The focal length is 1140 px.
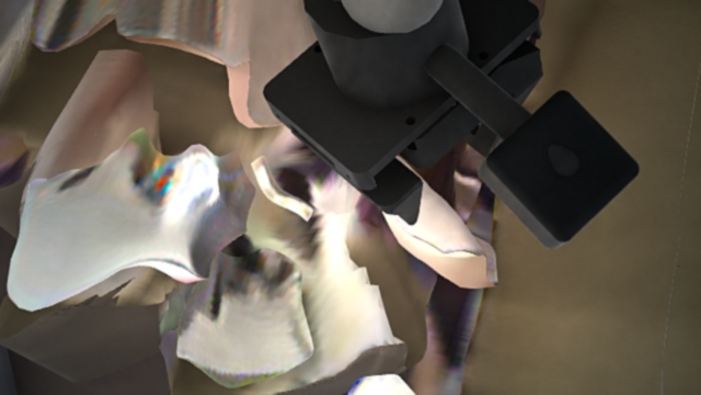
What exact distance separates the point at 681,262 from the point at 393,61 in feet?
0.969

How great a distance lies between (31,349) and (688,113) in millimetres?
406

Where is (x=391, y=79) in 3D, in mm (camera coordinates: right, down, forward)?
(16, -45, 429)

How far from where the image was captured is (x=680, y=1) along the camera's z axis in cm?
72.1

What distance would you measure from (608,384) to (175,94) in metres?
0.280

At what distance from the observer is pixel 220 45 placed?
0.501 meters

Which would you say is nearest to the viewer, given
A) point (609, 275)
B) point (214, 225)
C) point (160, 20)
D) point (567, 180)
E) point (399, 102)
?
point (567, 180)

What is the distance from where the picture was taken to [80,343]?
2.073 feet

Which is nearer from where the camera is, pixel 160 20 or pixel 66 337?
pixel 160 20

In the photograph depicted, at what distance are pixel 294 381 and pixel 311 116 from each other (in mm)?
208

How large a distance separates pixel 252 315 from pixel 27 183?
0.137 metres

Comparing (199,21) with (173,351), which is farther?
(173,351)

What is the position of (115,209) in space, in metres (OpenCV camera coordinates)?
(-0.114, 0.006, 0.552)

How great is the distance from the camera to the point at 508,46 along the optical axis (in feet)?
1.476

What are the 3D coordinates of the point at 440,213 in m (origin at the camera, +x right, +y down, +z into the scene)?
(0.046, 0.008, 0.575)

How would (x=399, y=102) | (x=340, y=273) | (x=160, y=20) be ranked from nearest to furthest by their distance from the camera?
(x=399, y=102)
(x=160, y=20)
(x=340, y=273)

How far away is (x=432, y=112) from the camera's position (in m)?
0.441

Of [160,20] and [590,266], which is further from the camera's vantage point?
[590,266]

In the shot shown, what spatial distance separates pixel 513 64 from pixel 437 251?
0.134 m

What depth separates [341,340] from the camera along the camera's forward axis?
0.596 m

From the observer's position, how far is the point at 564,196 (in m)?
0.401

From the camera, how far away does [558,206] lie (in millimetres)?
400

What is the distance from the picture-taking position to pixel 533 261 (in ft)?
2.166
